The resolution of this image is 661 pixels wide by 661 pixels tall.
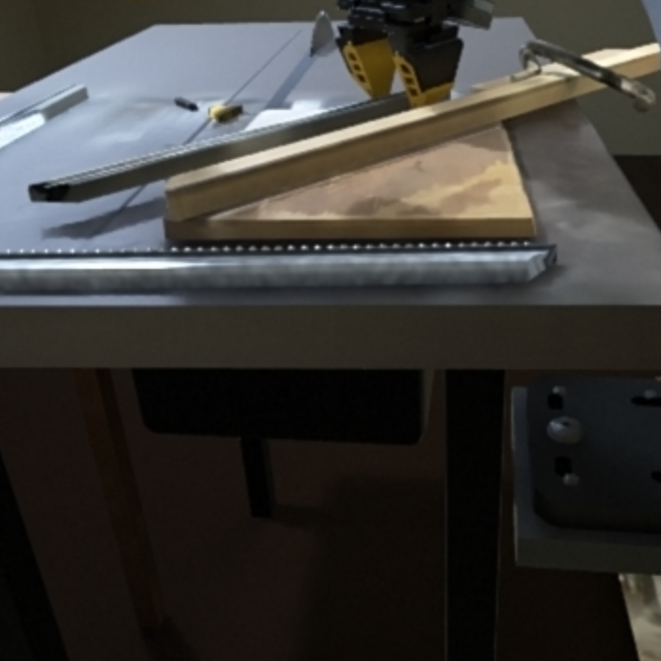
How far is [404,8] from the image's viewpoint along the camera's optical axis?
576mm

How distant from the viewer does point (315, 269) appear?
42.3cm

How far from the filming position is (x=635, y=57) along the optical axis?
73.2 cm

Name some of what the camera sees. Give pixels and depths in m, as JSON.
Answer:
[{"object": "silver metal moulding strip", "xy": [453, 262], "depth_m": 0.412}, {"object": "plywood board", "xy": [292, 194], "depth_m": 0.510}]

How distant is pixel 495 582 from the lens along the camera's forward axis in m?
0.656

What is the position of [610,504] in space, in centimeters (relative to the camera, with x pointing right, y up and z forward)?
(8.6, -5.3, 23.3)

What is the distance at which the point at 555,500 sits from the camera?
0.775ft

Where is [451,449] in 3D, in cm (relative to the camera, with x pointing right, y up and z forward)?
(9.5, -9.0, 59.1)

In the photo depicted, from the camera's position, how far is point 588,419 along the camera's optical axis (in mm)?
268

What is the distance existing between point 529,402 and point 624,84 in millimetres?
467

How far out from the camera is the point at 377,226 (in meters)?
0.469

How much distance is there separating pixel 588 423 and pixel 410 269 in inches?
6.72

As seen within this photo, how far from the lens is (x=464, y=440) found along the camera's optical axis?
584 millimetres

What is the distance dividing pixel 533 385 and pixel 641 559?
0.248 ft
